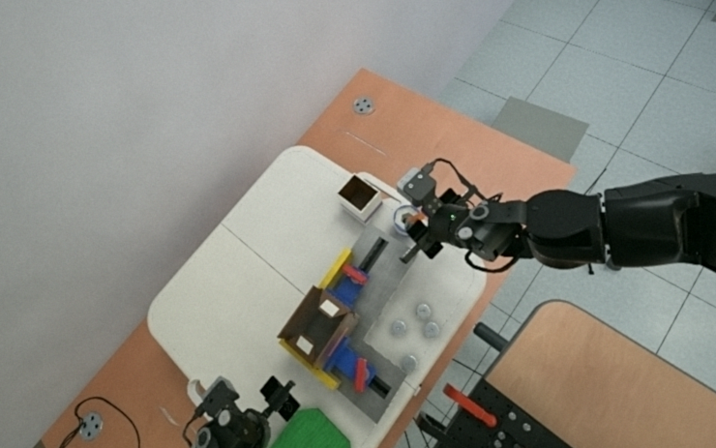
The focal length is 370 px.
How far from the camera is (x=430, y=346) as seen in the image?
669 mm

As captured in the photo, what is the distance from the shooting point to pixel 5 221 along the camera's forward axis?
0.554 meters

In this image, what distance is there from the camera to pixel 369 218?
0.738 meters

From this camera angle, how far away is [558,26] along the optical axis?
78.09 inches

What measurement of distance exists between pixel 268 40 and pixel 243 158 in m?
0.309

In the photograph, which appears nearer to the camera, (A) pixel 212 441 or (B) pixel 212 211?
(A) pixel 212 441

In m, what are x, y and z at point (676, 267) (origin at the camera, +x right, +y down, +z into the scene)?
(1.214, 0.158, 1.545)

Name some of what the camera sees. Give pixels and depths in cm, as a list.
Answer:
- jig [362,292]: 65.3 cm
- box [325,299]: 58.1 cm

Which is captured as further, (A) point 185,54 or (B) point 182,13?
(A) point 185,54

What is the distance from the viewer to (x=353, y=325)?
61.8cm

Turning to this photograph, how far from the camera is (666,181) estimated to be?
0.380 metres

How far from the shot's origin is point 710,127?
1.703 m

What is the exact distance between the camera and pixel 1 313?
0.642 m

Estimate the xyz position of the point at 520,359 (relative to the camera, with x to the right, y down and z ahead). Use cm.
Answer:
(33.3, 28.0, 82.8)

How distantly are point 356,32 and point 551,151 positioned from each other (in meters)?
1.011

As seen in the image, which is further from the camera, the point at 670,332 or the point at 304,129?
the point at 670,332

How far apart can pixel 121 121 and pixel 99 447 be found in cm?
81.9

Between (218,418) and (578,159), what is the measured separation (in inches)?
71.40
